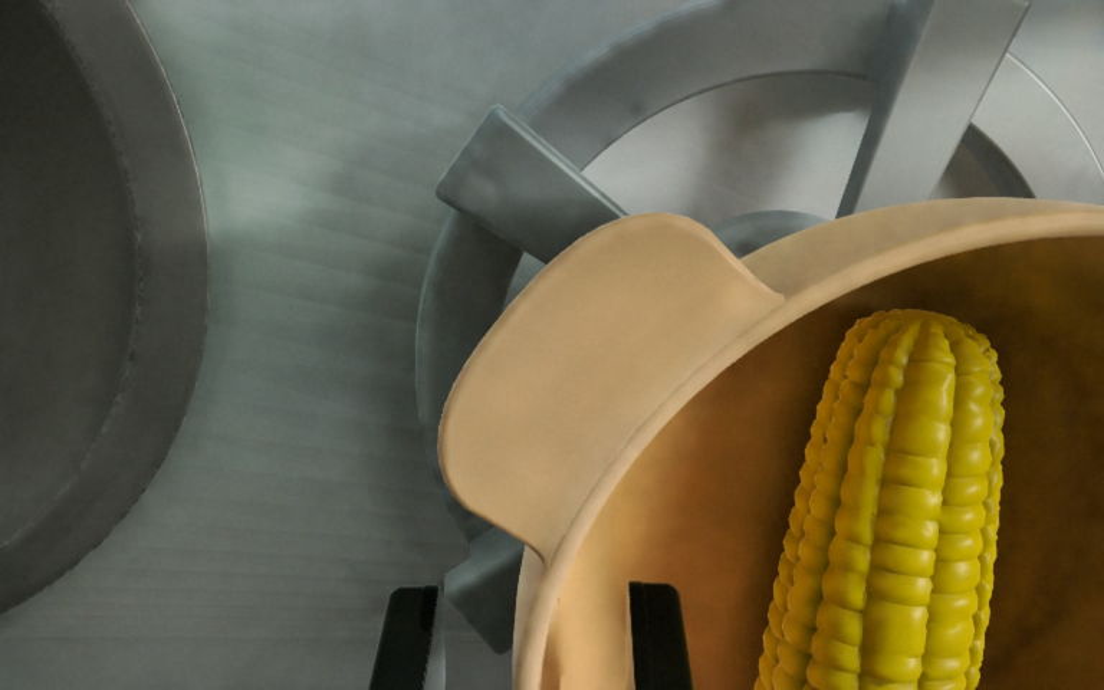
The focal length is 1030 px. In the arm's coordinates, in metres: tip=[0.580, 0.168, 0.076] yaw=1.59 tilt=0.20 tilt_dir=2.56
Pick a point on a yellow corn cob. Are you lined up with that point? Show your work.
Yellow corn cob: pixel (894, 456)
Going straight down, the gripper lands at: (529, 599)
Error right in the picture ≈ 0.049 m
Error up in the picture ≈ 0.024 m
Picture right, in the arm's axes = (cos(yaw), sin(yaw)) = (cos(1.59), sin(1.59)) = (-0.019, 1.000)
Picture up, in the arm's axes = (-sin(yaw), cos(yaw)) = (-1.000, -0.019)
Move = error right × picture right + error up × picture up = 0.049 × (-0.019, 1.000) + 0.024 × (-1.000, -0.019) = (-0.025, 0.049) m
Target = tip + move = (0.580, 0.168) + (-0.025, 0.049) = (0.555, 0.217) m
Length of the move = √((-0.025)² + 0.049²) = 0.055 m
Lined up (within 0.02 m)? 0.055 ≥ 0.02, so no
